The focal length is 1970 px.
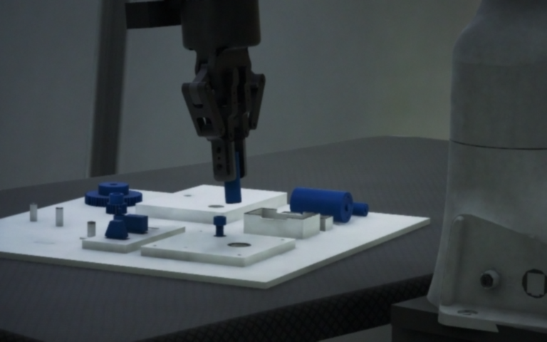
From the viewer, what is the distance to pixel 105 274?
5.911ft

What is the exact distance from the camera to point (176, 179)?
93.26 inches

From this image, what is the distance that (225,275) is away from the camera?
1.773 m

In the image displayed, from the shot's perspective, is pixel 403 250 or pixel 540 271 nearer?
pixel 540 271

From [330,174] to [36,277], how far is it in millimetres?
701

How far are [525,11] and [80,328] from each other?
1.451 feet

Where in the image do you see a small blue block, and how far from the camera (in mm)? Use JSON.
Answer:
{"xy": [118, 227], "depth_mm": 1890}

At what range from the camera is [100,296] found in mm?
1708

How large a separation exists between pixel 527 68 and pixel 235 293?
34.2 cm

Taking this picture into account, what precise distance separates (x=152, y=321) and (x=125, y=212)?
0.480m

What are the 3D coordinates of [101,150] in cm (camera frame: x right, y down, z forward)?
(-29.7, -3.5, 340.0)

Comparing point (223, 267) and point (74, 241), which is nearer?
point (223, 267)

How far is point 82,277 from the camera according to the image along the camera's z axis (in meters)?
1.788

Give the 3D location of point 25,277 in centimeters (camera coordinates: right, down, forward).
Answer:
(-22.5, 9.6, 178.4)

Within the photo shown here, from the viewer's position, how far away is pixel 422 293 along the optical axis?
180.4 centimetres

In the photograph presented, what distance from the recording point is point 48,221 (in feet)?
6.676

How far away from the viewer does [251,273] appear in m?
1.781

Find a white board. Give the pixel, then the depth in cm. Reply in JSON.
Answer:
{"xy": [270, 244], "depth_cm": 187.4}

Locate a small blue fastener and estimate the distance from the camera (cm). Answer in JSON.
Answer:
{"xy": [218, 220], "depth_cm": 190.7}

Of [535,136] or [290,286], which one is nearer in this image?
[535,136]
